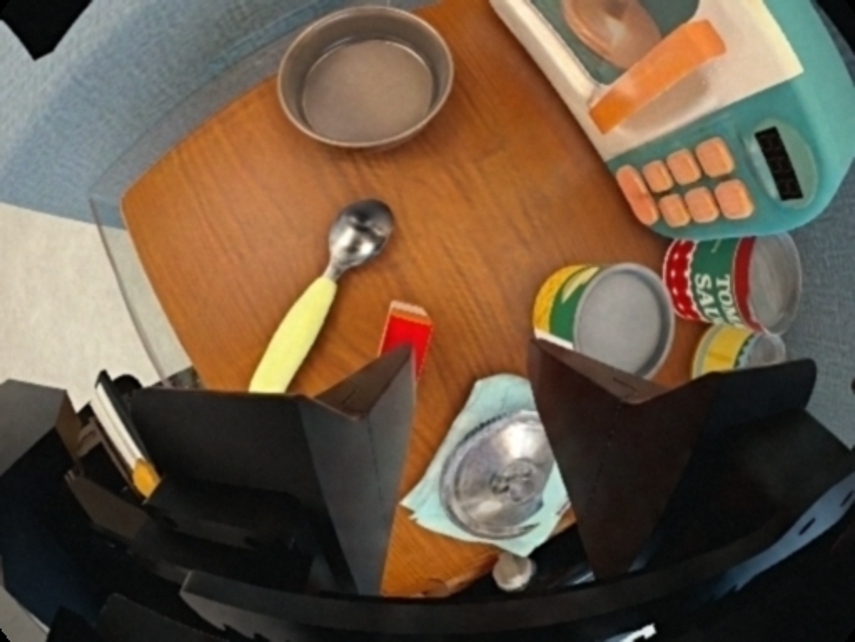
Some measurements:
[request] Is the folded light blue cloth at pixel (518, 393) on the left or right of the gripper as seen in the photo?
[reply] Right
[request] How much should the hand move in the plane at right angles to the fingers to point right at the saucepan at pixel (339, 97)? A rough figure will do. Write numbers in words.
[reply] Left seven centimetres; up eleven centimetres
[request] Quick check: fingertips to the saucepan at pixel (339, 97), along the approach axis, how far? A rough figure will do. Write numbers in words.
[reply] Twelve centimetres
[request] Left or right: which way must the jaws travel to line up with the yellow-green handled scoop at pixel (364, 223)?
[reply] Left
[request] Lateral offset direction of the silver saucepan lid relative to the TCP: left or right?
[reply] Right
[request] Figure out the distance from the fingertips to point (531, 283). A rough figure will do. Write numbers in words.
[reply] Twelve centimetres
